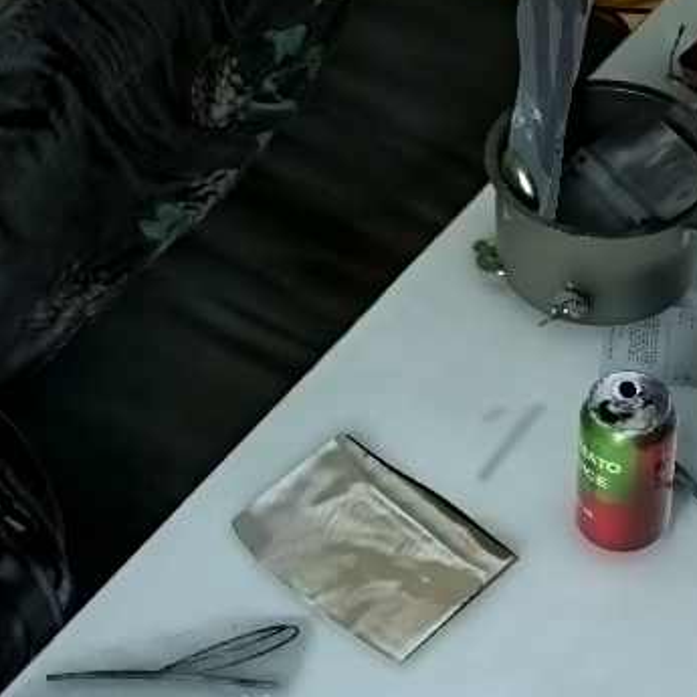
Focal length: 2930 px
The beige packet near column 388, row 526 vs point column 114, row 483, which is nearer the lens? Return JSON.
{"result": "beige packet near column 388, row 526"}
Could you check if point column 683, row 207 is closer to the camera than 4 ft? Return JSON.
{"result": false}
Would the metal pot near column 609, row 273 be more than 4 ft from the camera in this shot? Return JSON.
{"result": true}
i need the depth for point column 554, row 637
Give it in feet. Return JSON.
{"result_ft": 6.4}
